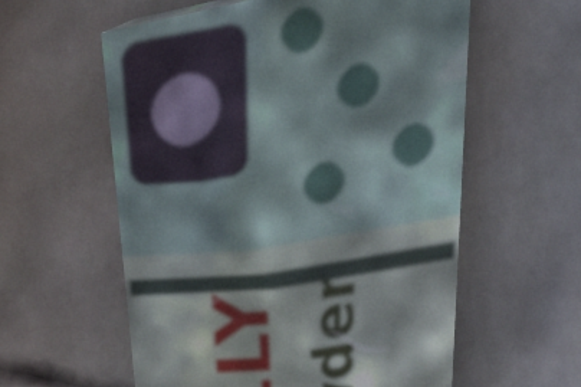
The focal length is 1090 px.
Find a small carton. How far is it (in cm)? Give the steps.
Pixel: (353, 115)
Edge pixels: (122, 246), (458, 246)
Size in pixels = 458 - 122 = 336 px
Actual size ≈ 6.2 cm
Distance = focal length × actual size / size in pixels = 1090 × 6.2 / 336 = 20.1 cm
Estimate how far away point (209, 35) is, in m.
0.192
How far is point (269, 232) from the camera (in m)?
0.201
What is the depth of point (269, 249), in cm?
20.2
